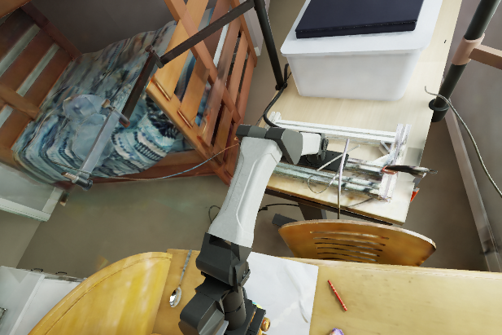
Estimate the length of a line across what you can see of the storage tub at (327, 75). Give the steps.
Real span ~ 42.8 cm
Opposite edges: (280, 50), (422, 50)
Span in pixels = 422 - 280 = 142 px
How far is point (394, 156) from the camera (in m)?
0.71
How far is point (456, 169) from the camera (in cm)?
136.7
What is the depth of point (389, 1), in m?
0.69
